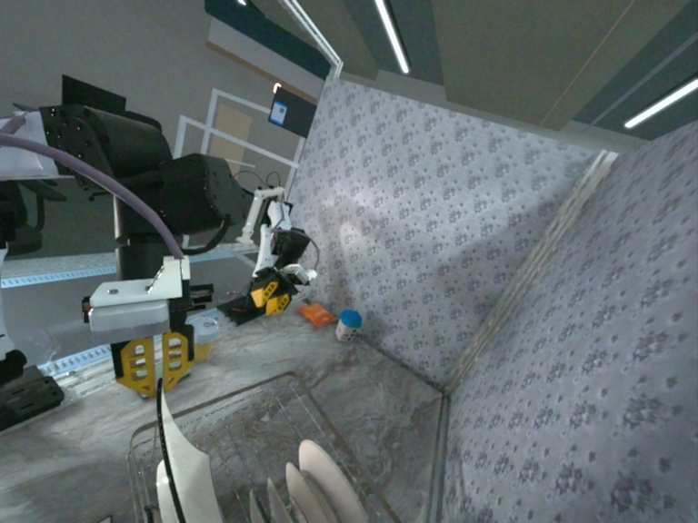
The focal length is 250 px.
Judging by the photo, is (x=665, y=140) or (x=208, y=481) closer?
(x=208, y=481)

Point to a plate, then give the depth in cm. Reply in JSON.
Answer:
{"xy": [276, 512], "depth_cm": 34.6}

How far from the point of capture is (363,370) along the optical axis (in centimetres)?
90.4

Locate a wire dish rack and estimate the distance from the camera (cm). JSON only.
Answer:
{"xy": [225, 396], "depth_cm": 50.9}

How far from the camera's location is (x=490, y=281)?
0.890 m

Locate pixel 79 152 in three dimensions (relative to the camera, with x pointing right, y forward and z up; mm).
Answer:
(-234, 218, 94)

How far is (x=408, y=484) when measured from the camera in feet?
1.976

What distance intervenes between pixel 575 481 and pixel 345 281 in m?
0.886

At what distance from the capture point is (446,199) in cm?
91.4

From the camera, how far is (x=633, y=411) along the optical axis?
296 mm

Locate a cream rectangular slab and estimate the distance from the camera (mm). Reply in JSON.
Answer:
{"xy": [183, 465], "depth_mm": 279}

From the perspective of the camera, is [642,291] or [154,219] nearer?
[154,219]

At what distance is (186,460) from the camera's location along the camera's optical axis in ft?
0.968

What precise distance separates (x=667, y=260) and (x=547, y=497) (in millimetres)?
377

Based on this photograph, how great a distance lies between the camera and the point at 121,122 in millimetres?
234

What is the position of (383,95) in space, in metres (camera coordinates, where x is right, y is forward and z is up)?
(0.130, 0.959, 0.634)

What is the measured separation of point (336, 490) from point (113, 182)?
45.7 cm

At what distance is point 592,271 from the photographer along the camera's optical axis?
1.727ft

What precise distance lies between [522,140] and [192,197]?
958mm

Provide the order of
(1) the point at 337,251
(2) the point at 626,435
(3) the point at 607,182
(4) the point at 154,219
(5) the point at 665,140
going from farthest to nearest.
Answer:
(1) the point at 337,251 > (3) the point at 607,182 > (5) the point at 665,140 > (2) the point at 626,435 > (4) the point at 154,219
